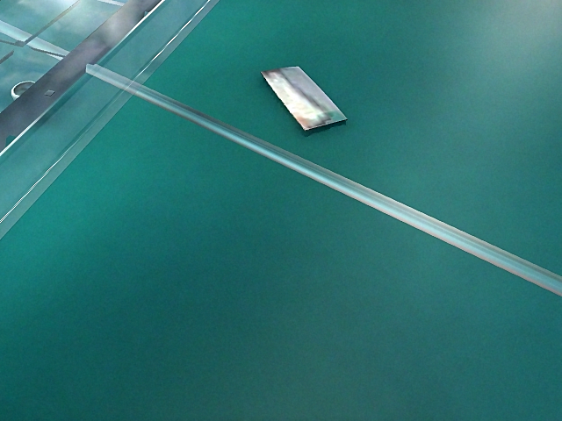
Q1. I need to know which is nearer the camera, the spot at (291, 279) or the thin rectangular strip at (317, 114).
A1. That would be the spot at (291, 279).

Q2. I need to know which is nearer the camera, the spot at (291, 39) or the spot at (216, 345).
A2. That would be the spot at (216, 345).

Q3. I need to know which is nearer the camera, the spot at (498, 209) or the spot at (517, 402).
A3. That would be the spot at (517, 402).

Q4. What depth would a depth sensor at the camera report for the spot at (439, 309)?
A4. Roughly 8.8 cm.

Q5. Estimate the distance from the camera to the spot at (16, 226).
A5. Roughly 10.0 cm.

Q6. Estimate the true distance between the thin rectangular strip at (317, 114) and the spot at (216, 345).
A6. Roughly 7.2 cm.

